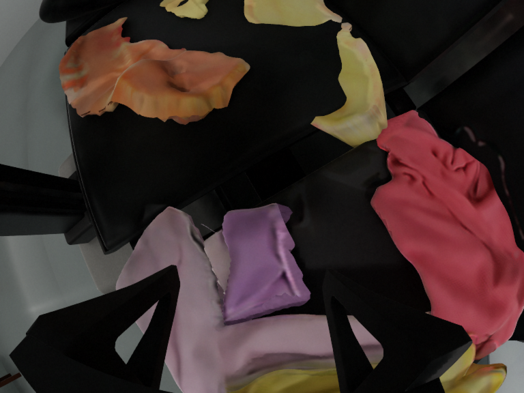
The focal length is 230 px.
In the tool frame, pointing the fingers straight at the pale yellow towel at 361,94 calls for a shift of 12.9 cm right and 11.0 cm up.
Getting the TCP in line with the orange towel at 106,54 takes 24.7 cm left and 20.6 cm up.
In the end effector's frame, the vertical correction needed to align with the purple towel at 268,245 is 3.6 cm down.
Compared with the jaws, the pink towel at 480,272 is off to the right.
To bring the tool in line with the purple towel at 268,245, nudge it right.
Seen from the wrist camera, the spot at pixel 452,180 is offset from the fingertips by 23.9 cm right.
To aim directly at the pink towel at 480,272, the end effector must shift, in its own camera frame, down.
